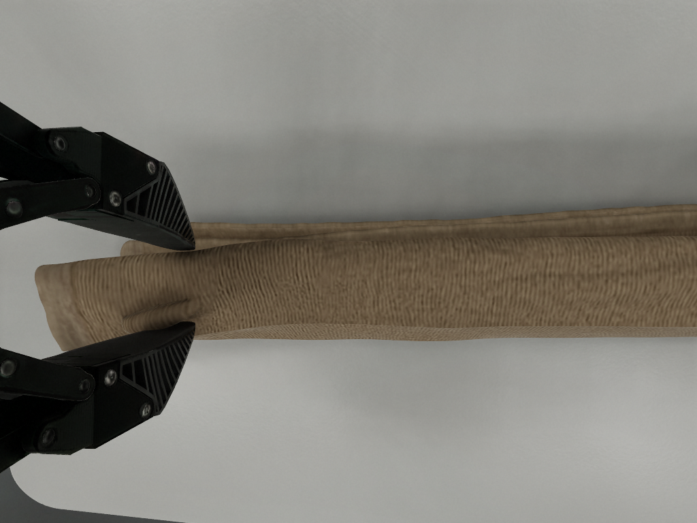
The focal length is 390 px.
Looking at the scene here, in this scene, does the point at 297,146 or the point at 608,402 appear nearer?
the point at 297,146

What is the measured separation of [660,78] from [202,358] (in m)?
0.340

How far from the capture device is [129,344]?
0.498ft

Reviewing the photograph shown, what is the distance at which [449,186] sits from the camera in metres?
0.243

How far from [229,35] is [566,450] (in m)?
0.363

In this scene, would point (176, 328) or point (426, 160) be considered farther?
point (426, 160)

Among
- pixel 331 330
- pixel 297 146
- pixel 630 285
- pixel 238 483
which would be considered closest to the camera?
pixel 630 285

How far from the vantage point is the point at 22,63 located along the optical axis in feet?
0.786

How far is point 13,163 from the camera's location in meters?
0.097

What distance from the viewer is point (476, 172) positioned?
23.9 cm

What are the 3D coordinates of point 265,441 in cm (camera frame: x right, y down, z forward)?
(-6.6, 14.3, 31.0)

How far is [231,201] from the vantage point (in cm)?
25.5

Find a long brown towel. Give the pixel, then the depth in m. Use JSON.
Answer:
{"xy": [329, 297], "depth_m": 0.197}

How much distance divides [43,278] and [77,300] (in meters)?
0.019

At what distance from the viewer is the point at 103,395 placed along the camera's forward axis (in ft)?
0.392

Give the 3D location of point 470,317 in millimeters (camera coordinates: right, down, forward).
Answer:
(60, 28, 192)

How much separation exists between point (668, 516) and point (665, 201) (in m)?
0.250

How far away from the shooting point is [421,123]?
233 mm
